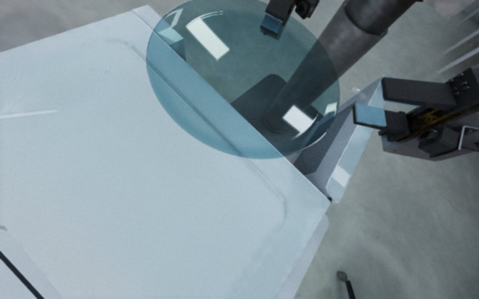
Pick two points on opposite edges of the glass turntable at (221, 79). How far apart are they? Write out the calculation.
True span ≈ 24.4 cm
Opposite edges: (149, 79), (337, 79)
Span in the image = 337 - 149 = 188 px
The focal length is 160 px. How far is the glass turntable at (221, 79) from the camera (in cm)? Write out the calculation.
Depth = focal length * true span / span in the image = 160 * 24.4 / 188 = 20.8 cm
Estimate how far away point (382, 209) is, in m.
1.479
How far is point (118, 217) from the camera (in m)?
0.170
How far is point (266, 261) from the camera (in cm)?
18.8
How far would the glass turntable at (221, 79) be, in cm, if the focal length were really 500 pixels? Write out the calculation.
Depth = focal length * true span / span in the image = 500 * 24.4 / 188 = 64.9 cm
